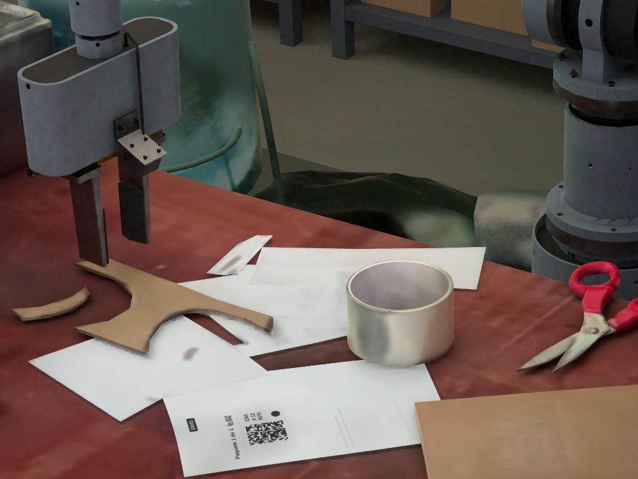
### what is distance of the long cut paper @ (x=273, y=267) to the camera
201 centimetres

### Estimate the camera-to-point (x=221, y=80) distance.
318 centimetres

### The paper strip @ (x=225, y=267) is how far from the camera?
201 centimetres

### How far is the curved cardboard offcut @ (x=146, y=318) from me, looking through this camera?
193 centimetres

